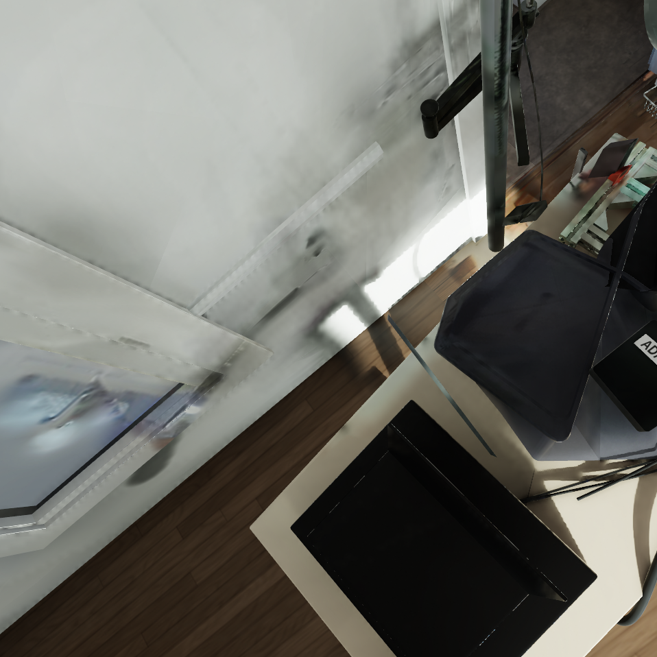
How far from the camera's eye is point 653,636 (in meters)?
1.61

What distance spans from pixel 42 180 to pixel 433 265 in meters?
1.46

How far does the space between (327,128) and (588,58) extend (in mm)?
1557

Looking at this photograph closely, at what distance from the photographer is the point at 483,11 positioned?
0.57 meters

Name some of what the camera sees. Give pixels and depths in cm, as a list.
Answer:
- small black equipment box (629, 367): 86.5 cm

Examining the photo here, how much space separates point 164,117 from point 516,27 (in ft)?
2.03

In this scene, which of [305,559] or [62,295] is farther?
[305,559]

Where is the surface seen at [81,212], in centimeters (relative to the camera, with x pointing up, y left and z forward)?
(18.2, 38.8, 85.2)

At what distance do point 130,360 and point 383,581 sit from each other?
0.72 metres

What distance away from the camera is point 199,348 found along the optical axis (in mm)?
1365

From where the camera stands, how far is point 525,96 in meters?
2.09

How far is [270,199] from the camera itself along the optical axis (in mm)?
1111

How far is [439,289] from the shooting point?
2.03 m

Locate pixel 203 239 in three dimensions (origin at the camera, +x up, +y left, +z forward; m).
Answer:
(0.179, 0.250, 1.080)

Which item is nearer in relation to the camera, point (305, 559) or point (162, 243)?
point (162, 243)

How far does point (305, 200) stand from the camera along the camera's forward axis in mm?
1190

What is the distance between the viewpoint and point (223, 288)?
4.027ft

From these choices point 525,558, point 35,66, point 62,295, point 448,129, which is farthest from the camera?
point 448,129
